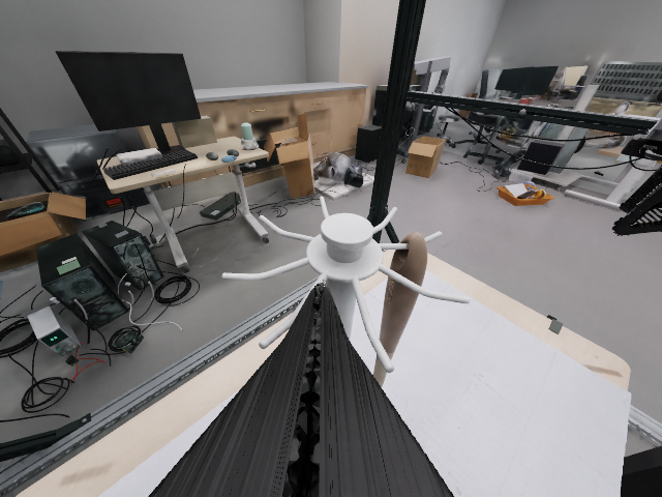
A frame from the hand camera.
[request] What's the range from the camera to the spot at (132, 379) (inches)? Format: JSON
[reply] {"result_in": 41.9}
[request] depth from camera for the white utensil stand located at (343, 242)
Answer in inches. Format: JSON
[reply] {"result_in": 4.1}
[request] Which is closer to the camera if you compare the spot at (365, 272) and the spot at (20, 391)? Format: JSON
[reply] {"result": "spot at (365, 272)"}
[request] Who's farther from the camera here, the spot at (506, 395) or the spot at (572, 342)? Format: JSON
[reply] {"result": "spot at (572, 342)"}
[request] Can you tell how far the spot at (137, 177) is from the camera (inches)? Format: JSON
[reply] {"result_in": 48.8}
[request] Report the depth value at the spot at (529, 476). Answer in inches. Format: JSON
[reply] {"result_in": 14.4}
